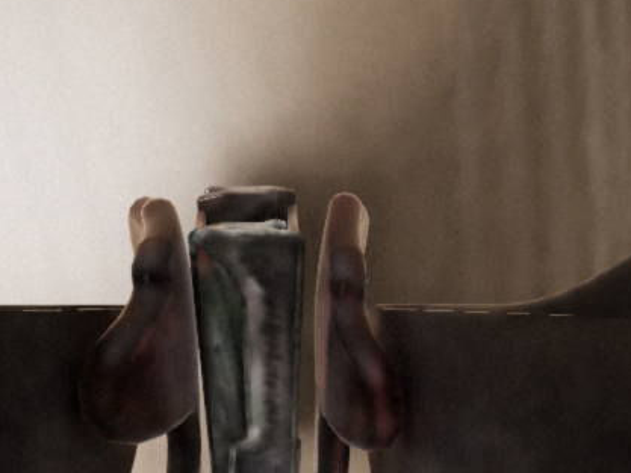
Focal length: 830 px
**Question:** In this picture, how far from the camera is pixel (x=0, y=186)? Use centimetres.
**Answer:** Depth: 12.6 centimetres.

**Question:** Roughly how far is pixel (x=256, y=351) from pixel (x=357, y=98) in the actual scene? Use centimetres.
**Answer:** About 5.0 centimetres.

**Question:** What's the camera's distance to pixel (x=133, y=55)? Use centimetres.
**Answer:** It's roughly 12.1 centimetres from the lens.

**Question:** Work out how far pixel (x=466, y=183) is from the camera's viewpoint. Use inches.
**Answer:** It's roughly 5.0 inches from the lens.

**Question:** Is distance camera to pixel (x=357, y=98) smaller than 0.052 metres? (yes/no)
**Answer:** no

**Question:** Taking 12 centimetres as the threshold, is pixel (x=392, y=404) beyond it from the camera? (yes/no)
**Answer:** no

